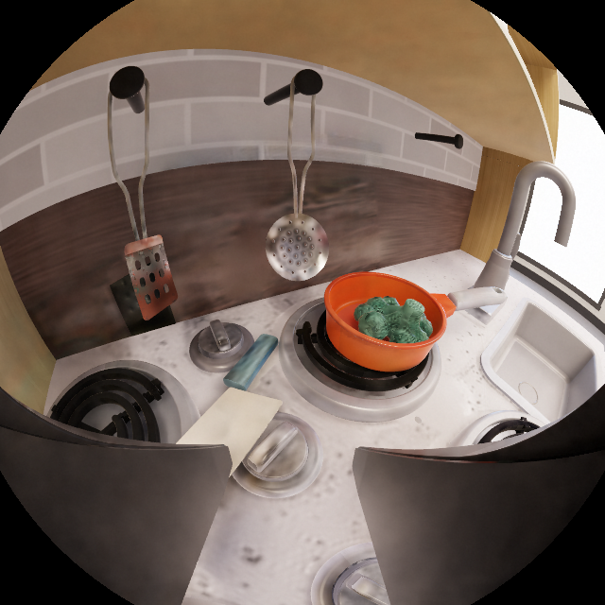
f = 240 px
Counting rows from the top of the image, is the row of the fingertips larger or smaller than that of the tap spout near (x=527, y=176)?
larger
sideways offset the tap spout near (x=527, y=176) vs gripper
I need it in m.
right by 0.245
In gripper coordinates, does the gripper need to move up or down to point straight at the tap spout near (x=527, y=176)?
up
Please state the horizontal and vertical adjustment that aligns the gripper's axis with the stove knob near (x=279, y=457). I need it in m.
left by 0.008, then down by 0.025
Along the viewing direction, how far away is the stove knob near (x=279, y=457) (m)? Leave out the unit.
0.104
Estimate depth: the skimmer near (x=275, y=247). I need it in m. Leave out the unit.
0.152
